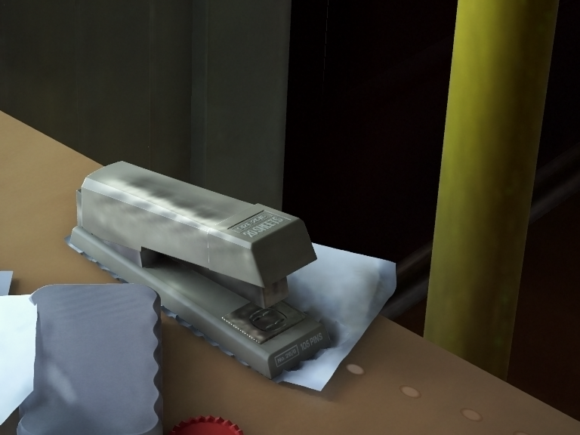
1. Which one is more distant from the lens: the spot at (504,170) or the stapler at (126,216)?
The spot at (504,170).
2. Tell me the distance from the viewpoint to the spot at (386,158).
2.0 m.
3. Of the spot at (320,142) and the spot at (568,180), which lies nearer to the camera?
The spot at (320,142).
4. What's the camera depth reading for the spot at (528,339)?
2.0 m.
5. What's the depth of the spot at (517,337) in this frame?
2.0 m.
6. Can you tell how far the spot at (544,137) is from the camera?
2.2 m.
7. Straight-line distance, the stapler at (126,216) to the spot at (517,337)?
1.3 m.
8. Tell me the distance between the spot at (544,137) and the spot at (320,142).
0.5 m.
